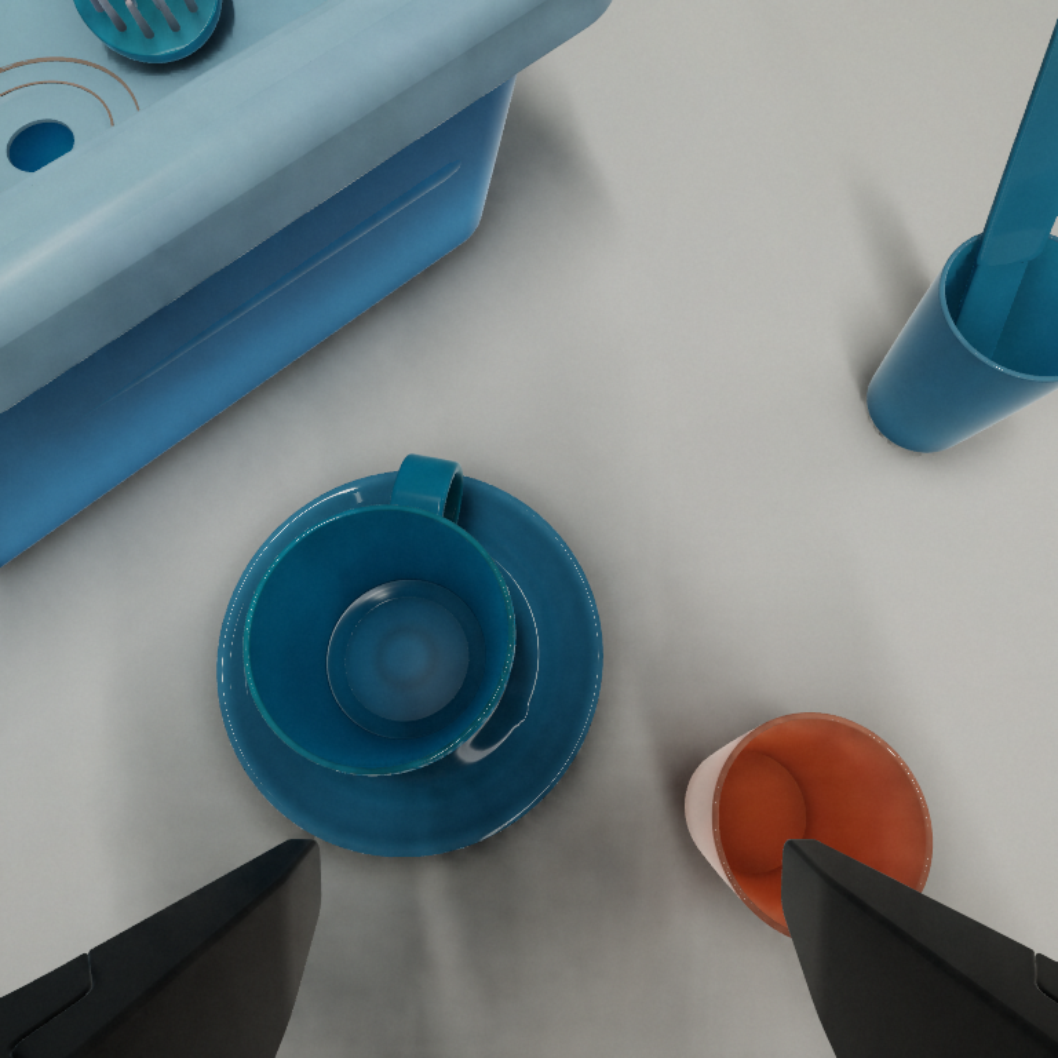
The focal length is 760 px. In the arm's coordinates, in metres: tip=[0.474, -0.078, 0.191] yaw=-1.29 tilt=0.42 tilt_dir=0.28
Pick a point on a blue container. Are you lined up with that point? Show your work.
Blue container: at (434, 646)
Going straight down, the gripper lands at: (541, 828)
Gap right in the picture ≈ -0.027 m
Gap up in the picture ≈ 0.045 m
Picture right, in the arm's axes = (cos(yaw), sin(yaw)) = (cos(-1.29), sin(-1.29)) = (0.277, -0.961)
Picture up, in the arm's axes = (-sin(yaw), cos(yaw)) = (0.961, 0.277)
Move = gap right × picture right + gap up × picture up = -0.027 × (0.277, -0.961) + 0.045 × (0.961, 0.277) = (0.036, 0.038) m
New position = tip + move = (0.474, -0.078) + (0.036, 0.038) = (0.510, -0.040) m
Length of the move = √(0.036² + 0.038²) = 0.052 m
Lined up (within 0.02 m)? 0.052 ≥ 0.02, so no
